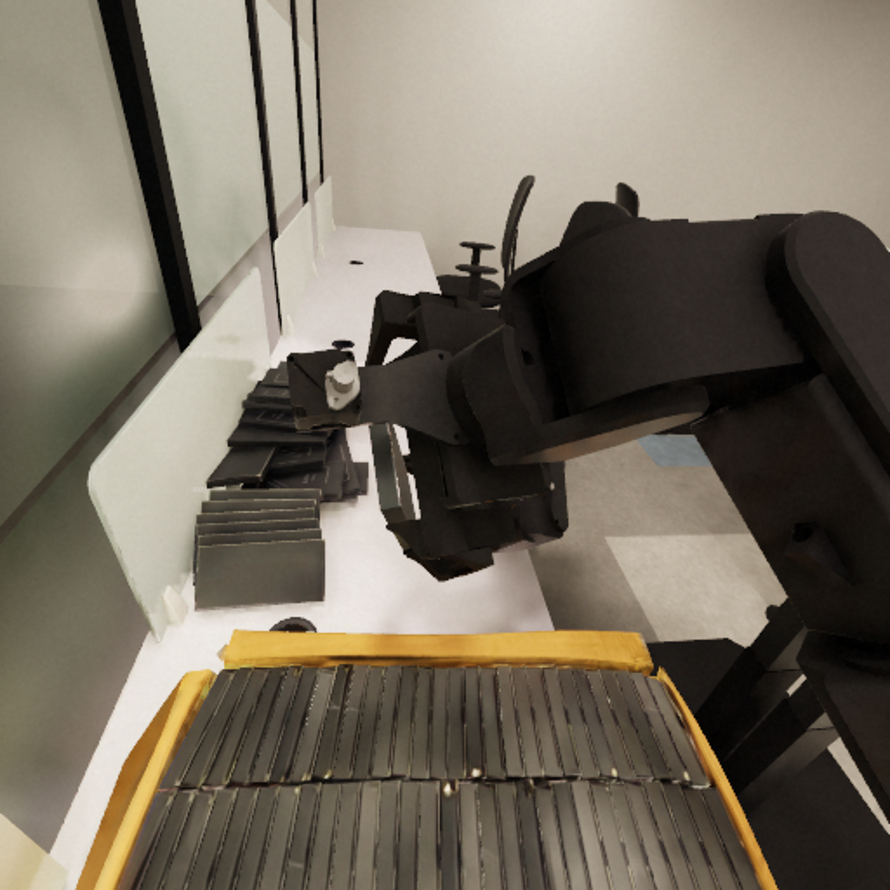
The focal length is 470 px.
[INFO] required jaw opening for the black box at [247, 579] (m): 0.094
[INFO] nearer of the glass divider at [155, 454] and the large cardboard box at [256, 650]: large cardboard box
[INFO] nearer item, the heaped black box at [256, 437] vs the black box at [247, 579]: black box
